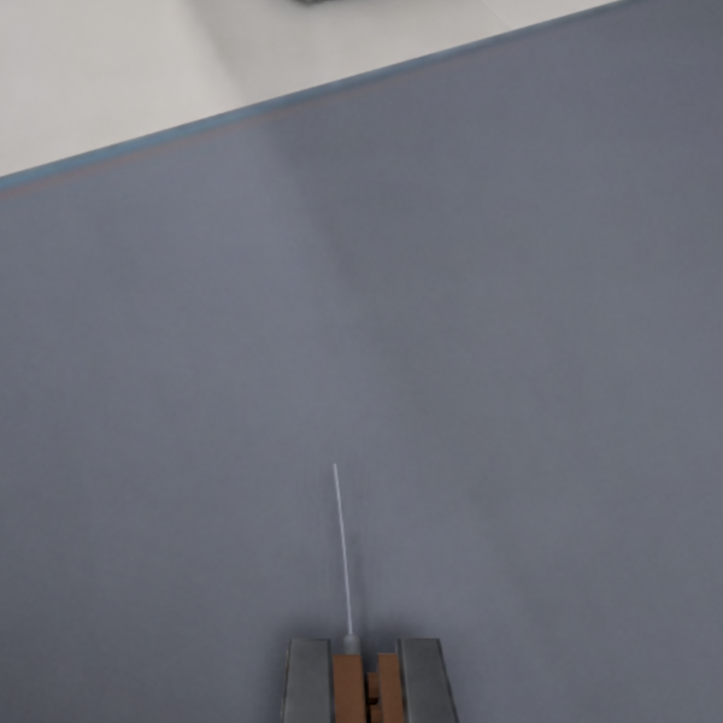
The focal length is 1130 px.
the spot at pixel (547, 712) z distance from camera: 13.8 cm
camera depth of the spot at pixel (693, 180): 16.4 cm
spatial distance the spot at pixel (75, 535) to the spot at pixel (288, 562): 2.8 cm
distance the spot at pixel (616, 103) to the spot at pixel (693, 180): 1.6 cm
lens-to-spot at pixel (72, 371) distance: 14.9 cm
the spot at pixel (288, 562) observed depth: 14.2 cm
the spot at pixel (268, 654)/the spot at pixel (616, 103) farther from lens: The spot at pixel (616, 103)
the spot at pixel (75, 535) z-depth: 14.1 cm
